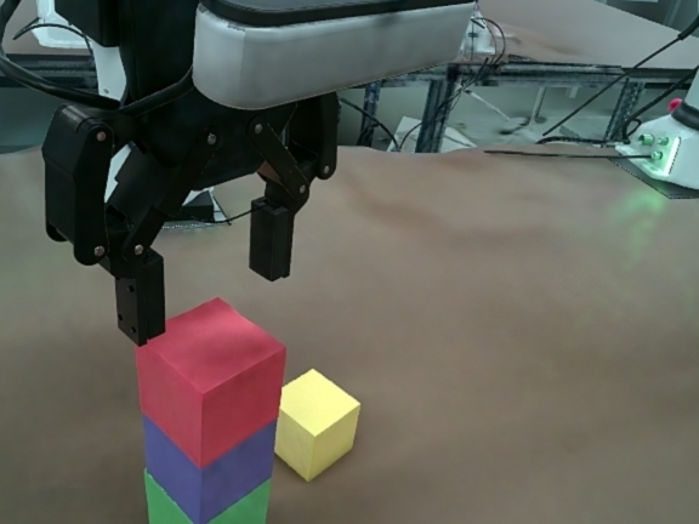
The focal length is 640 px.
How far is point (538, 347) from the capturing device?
0.771 m

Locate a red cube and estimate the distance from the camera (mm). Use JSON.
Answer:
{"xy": [178, 370], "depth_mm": 331}

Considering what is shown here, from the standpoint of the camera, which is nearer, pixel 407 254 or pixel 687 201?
pixel 407 254

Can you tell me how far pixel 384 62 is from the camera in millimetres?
217

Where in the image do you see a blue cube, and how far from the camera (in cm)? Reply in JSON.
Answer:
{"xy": [234, 465], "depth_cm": 37.9}

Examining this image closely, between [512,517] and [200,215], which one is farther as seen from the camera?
[200,215]

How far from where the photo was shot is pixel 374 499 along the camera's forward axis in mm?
559

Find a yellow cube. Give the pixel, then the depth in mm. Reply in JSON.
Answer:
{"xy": [325, 413], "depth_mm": 555}

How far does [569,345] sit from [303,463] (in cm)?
38.9

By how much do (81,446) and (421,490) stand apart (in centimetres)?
30.6

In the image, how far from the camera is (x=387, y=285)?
838 mm

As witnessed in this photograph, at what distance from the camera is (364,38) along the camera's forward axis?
7.96 inches

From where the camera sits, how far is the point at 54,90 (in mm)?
229

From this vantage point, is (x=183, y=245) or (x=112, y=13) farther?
(x=183, y=245)

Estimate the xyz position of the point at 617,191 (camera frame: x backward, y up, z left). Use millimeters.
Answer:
(-1198, 132, -496)

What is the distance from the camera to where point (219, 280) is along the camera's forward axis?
797 mm

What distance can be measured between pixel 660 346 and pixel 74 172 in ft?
2.510

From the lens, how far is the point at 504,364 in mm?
736

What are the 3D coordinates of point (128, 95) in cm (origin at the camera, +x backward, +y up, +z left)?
(-26.0, 6.9, 9.1)

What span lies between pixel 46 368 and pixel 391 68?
550mm
